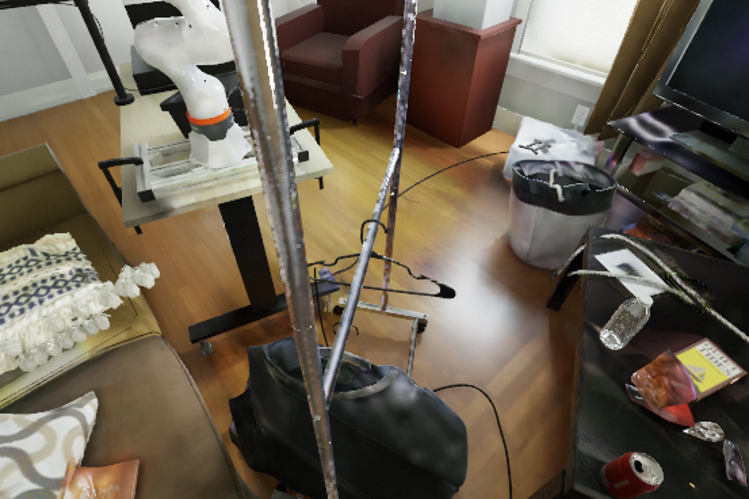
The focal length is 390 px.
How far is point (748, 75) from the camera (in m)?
1.415
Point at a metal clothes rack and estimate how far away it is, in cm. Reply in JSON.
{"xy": [259, 87], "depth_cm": 21.1}
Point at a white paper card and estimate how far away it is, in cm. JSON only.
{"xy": [634, 267], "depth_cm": 125.7}
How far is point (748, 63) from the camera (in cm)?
140.7
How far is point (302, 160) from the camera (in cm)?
124.5
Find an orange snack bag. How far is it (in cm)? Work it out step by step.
Location: (673, 389)
Edge pixels: (650, 409), (691, 380)
Size in the image = sqrt((691 - 650)**2 + (409 - 380)**2) = 50 px
True size ~ 11.8 cm
Distance from the camera = focal length * true size / size in the image = 390 * 11.8 / 50 = 92.0 cm
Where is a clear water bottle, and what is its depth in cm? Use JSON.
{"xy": [615, 328], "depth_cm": 101.4}
